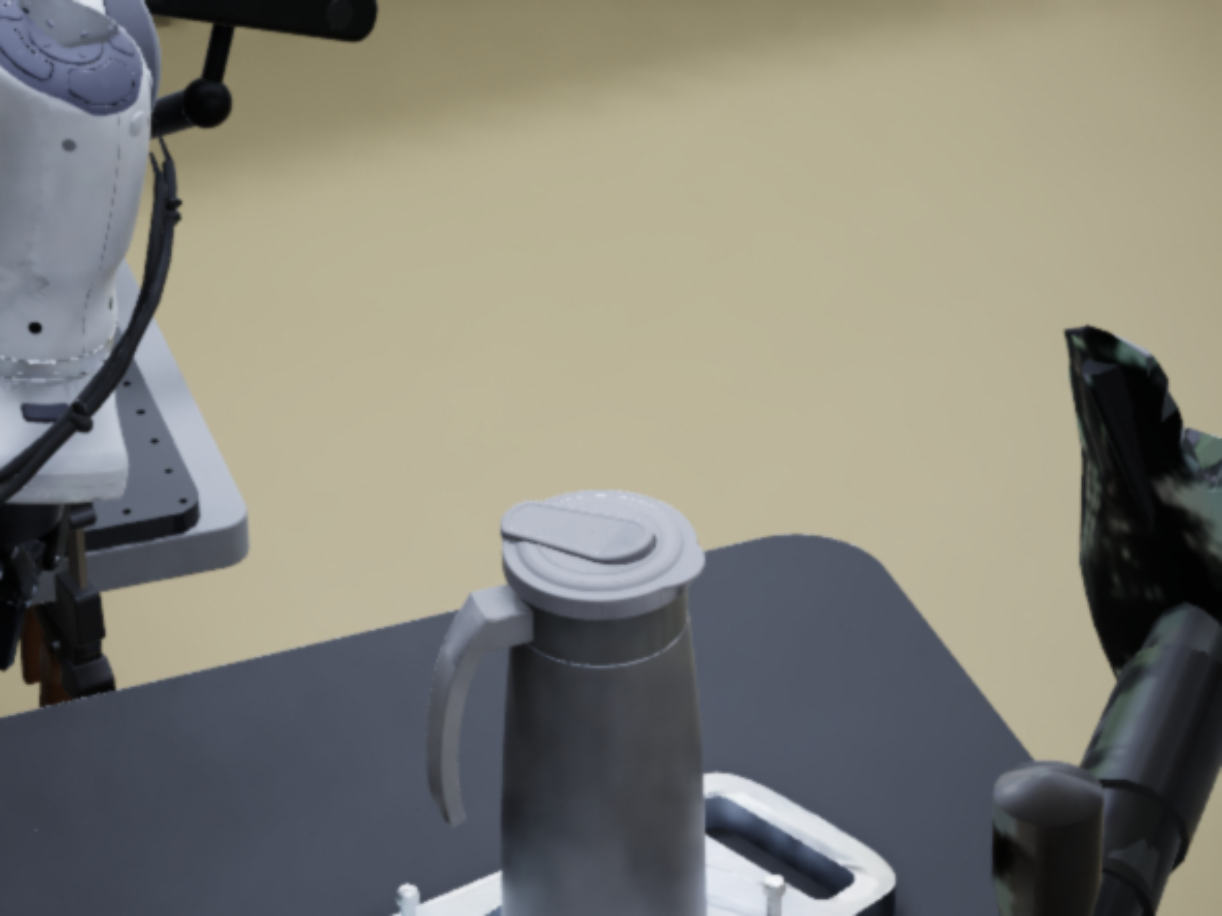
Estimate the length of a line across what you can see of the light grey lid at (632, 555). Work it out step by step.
Physical size ≈ 8.9 cm
Endpoints: (502, 555), (704, 555)
Size in the image = 704 - 502 = 202 px
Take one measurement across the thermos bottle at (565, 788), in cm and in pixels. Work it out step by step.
Physical size ≈ 12.4 cm
Endpoints: (430, 792), (702, 784)
Size in the image = √((702 - 430)² + (792 - 784)²) = 272 px
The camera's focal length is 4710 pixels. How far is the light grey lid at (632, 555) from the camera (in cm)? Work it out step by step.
Depth = focal length × physical size / size in the image = 4710 × 8.9 / 202 = 207.5 cm
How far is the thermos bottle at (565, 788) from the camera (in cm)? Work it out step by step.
Depth = focal length × physical size / size in the image = 4710 × 12.4 / 272 = 214.7 cm
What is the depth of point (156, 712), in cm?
241.8
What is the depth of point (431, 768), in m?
2.125
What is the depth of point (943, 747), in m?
2.373
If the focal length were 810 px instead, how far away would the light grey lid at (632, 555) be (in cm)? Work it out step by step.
Depth = focal length × physical size / size in the image = 810 × 8.9 / 202 = 35.7 cm
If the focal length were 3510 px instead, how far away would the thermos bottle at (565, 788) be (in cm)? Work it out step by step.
Depth = focal length × physical size / size in the image = 3510 × 12.4 / 272 = 160.0 cm
